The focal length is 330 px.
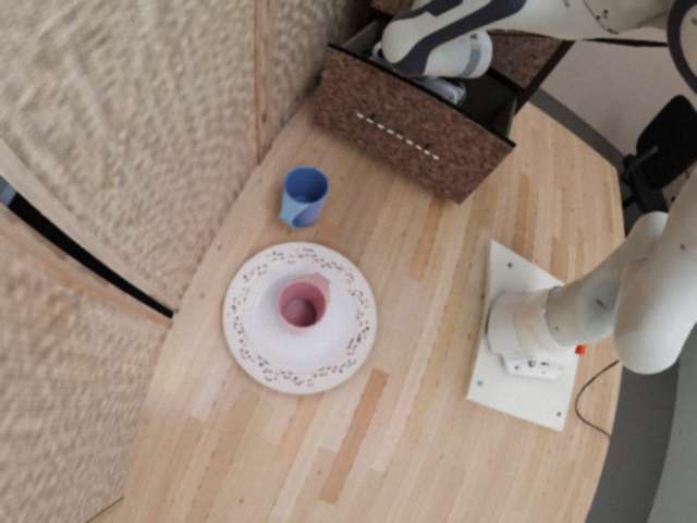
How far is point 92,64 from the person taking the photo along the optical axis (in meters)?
0.159

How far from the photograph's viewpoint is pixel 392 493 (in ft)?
1.632

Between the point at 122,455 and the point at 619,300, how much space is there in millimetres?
777

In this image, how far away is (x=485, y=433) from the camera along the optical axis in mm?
566

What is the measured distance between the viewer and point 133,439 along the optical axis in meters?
0.429

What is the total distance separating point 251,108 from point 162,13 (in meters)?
0.296

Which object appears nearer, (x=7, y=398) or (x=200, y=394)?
(x=7, y=398)

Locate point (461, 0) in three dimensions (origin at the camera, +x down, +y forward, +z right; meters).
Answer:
(-0.294, 0.275, 0.127)

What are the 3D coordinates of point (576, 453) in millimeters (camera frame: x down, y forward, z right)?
(474, 580, 562)

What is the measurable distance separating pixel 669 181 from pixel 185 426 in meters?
2.318

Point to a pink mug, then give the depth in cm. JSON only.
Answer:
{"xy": [298, 308], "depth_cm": 57.2}

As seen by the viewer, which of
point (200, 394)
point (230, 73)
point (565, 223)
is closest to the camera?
point (230, 73)

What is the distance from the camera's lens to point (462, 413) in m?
0.573

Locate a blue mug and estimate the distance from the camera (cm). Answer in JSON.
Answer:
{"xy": [310, 191], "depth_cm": 63.5}

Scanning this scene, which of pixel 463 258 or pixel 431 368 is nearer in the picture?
pixel 431 368

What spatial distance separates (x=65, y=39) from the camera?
123 mm

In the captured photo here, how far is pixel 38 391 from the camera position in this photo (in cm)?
19.4

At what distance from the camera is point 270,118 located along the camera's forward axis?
59.1 cm

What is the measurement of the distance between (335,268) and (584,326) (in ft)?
1.438
